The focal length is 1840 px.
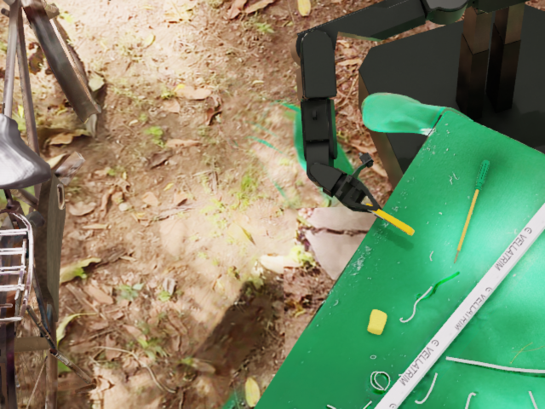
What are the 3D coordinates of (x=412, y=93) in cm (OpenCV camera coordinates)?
(41.3, -32.7, 543.4)

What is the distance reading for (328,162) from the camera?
4.559 m

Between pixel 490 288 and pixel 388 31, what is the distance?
0.690 m

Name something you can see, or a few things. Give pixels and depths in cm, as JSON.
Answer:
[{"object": "yellow utility knife", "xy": [382, 216], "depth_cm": 450.1}, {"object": "long white trim profile", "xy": [453, 321], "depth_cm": 441.4}]

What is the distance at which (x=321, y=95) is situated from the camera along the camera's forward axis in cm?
453.8

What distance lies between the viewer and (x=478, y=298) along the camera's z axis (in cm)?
444.1

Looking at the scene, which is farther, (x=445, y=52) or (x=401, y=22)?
(x=445, y=52)

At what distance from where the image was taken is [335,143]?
15.054 feet

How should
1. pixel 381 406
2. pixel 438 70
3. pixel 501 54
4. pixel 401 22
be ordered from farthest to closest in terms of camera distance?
pixel 438 70 > pixel 501 54 > pixel 401 22 > pixel 381 406

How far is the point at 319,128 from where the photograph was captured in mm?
4571

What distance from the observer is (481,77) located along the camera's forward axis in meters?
5.188

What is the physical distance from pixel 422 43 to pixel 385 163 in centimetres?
37.7

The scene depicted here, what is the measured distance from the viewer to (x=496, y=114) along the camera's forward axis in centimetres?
538.6

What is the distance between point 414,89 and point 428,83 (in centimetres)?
4.8

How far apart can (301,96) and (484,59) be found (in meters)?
0.759

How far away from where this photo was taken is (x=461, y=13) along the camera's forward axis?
465.0cm

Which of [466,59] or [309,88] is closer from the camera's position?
[309,88]

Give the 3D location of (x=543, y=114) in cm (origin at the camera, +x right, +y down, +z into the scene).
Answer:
(79.1, -26.2, 538.0)
